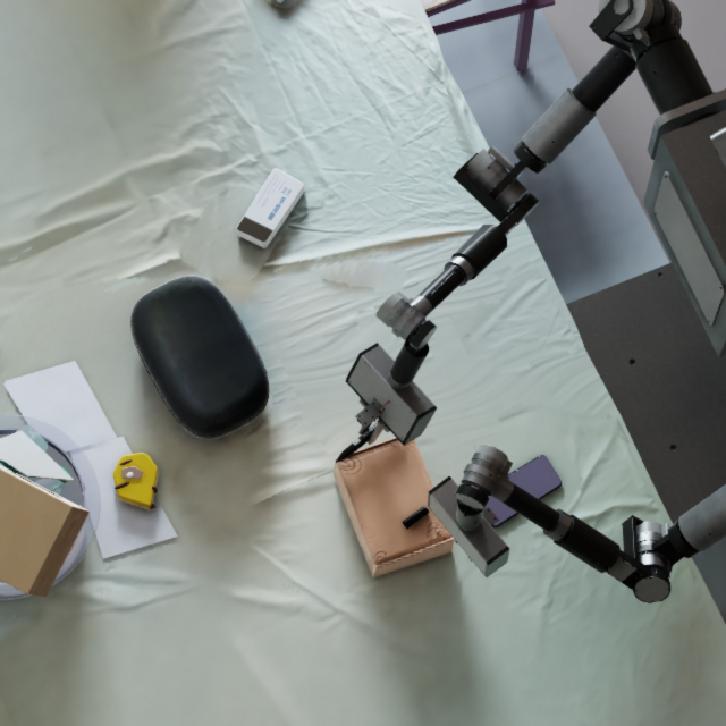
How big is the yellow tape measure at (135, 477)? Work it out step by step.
Physical size ≈ 9.4 cm
Endpoints: (133, 505), (137, 452)
Apparent size = √((137 − 133)² + (505 − 452)²) = 53 px
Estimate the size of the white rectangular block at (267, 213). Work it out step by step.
Physical size ≈ 14.3 cm
Endpoints: (250, 241), (291, 176)
Apparent size = √((291 − 250)² + (241 − 176)²) = 77 px
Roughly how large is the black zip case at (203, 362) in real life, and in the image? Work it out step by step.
Physical size ≈ 29.2 cm
Endpoints: (162, 284), (238, 429)
Apparent size = √((238 − 162)² + (429 − 284)²) = 164 px
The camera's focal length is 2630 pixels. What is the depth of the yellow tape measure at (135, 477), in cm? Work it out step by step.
Depth = focal length × physical size ÷ apparent size = 2630 × 9.4 ÷ 53 = 466.5 cm
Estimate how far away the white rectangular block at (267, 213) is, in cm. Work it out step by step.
Depth = focal length × physical size ÷ apparent size = 2630 × 14.3 ÷ 77 = 488.4 cm
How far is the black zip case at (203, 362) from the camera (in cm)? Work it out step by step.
Depth = focal length × physical size ÷ apparent size = 2630 × 29.2 ÷ 164 = 468.3 cm
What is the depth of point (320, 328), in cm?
469.9
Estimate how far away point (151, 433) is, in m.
4.635
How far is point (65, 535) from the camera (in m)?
4.349
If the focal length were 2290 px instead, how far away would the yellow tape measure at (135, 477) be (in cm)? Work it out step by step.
Depth = focal length × physical size ÷ apparent size = 2290 × 9.4 ÷ 53 = 406.2 cm
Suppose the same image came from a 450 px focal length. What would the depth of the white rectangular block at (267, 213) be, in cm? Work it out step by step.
Depth = focal length × physical size ÷ apparent size = 450 × 14.3 ÷ 77 = 83.6 cm
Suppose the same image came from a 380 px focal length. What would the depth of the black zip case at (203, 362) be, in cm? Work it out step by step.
Depth = focal length × physical size ÷ apparent size = 380 × 29.2 ÷ 164 = 67.7 cm
